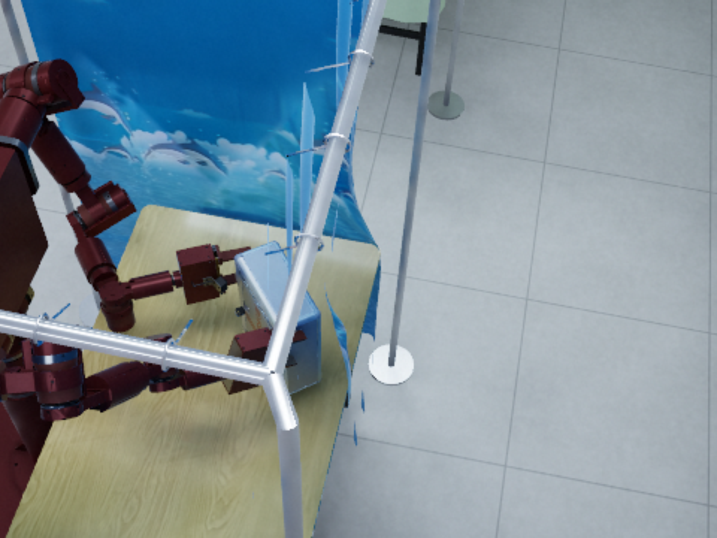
**Question:** Tell me how far into the scene pixel (441, 132) sits, measured from the camera. A rough figure will do.
**Answer:** Roughly 12 feet

**Question:** Is it pixel (160, 274) or pixel (47, 286) that's closer to the camera?
**Answer:** Pixel (160, 274)

**Question:** Estimate, in the real 3D scene, the distance from pixel (441, 132) to pixel (604, 329). A rough figure will do.
**Answer:** Roughly 3 feet

